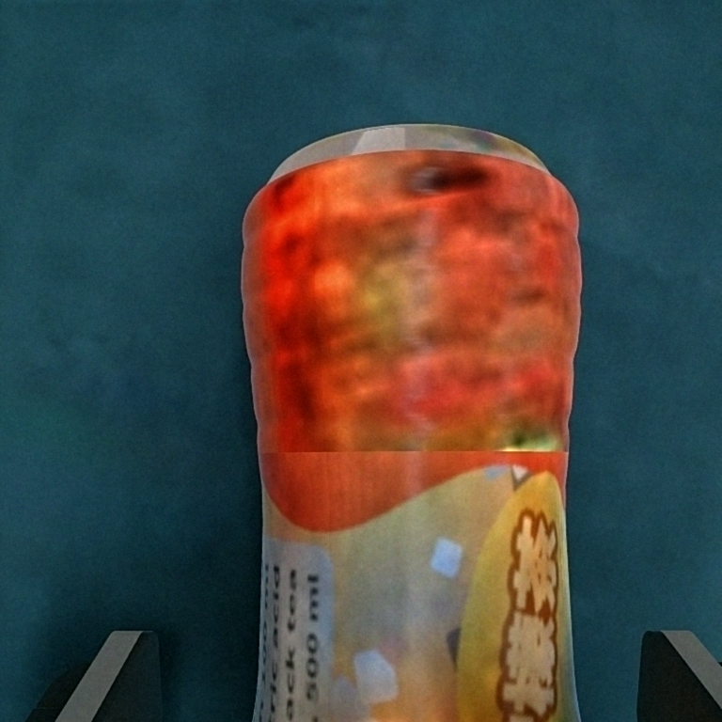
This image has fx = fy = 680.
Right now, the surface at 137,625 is 6 centimetres from the gripper tips.
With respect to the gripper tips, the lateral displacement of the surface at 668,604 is 7 centimetres right.
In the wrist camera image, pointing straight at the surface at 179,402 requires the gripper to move up.
